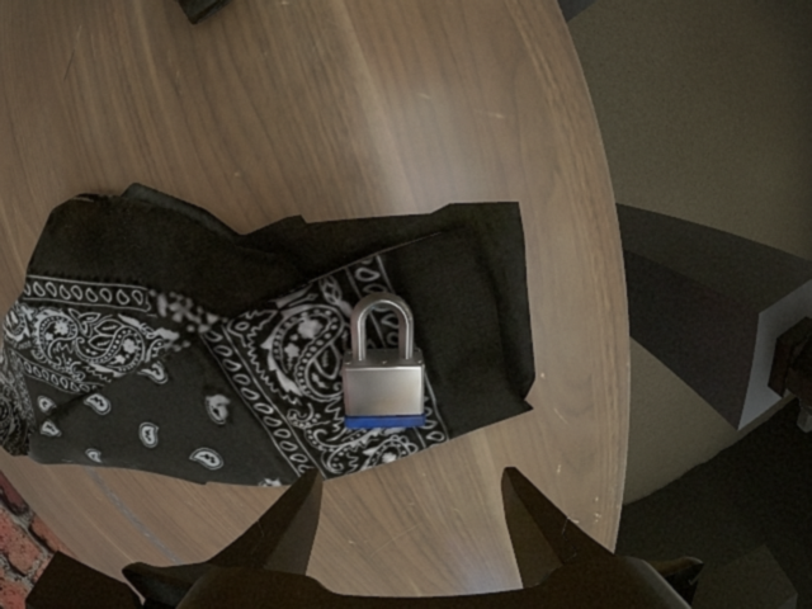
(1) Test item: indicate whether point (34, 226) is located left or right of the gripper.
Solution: Left.
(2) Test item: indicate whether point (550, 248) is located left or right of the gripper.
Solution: Right.
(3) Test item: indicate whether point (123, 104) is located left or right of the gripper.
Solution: Left.
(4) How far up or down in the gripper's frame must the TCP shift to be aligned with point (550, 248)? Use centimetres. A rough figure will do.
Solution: Up 7 cm.
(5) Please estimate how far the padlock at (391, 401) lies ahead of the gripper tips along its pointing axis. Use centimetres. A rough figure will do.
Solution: Around 6 cm.
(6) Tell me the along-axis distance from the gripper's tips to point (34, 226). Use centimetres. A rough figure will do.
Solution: Around 7 cm.
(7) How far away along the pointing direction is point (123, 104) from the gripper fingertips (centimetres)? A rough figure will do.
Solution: Around 8 cm.
